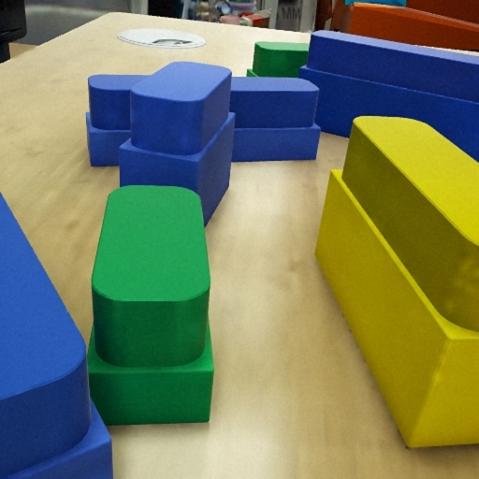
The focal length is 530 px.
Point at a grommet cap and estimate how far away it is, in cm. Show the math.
Position in the image: (150, 37)
Edge pixels: (119, 34), (203, 39)
Span in the image = sqrt((203 - 119)^2 + (39 - 34)^2) = 84 px
Physical span ≈ 8.9 cm
Distance from the camera = focal length * physical span / span in the image = 530 * 8.9 / 84 = 56.2 cm
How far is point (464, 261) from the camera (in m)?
0.12
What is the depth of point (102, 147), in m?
0.27
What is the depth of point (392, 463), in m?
0.14
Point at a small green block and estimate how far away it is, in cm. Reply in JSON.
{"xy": [170, 360], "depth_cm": 13.0}
